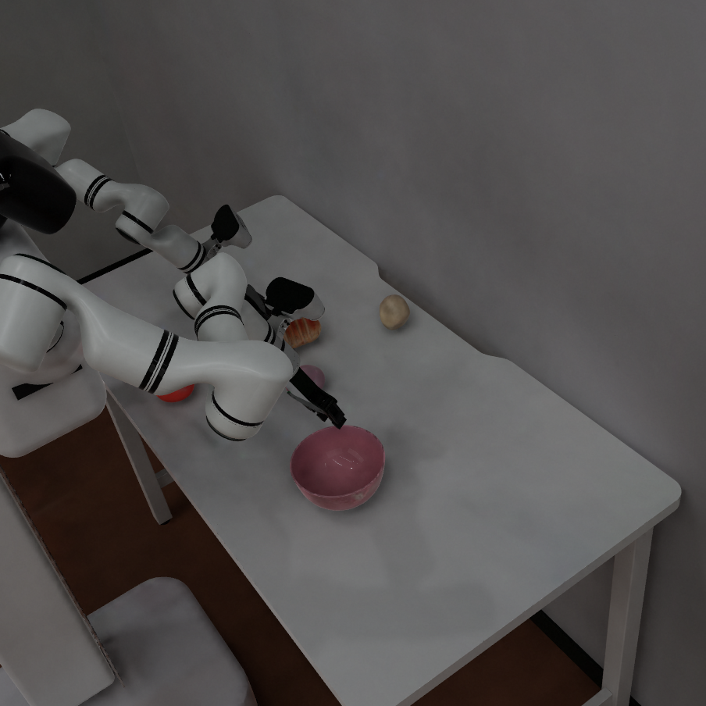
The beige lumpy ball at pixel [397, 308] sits 1.72m from the camera.
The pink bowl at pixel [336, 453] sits 1.49m from the camera.
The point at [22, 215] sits 1.09m from the camera.
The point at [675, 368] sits 1.28m from the camera.
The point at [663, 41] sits 1.04m from the camera.
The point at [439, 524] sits 1.39m from the camera.
